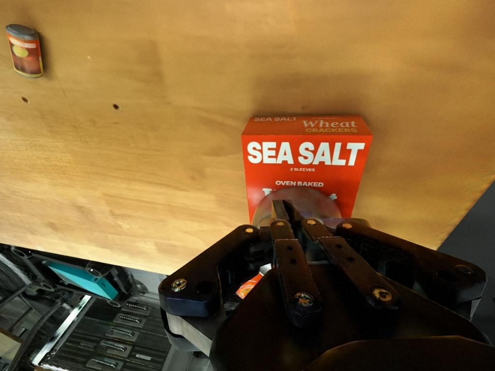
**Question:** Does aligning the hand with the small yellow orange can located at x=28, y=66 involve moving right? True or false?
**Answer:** False

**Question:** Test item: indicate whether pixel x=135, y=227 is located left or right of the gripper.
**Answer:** Left

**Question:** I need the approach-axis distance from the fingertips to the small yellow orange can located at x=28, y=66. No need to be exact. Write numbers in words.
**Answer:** Seven inches

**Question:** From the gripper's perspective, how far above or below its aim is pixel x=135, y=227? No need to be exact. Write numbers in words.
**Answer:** Seven inches down

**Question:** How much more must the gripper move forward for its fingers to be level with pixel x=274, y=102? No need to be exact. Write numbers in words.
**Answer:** Five inches

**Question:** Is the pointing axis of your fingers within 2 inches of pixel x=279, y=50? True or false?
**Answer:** False

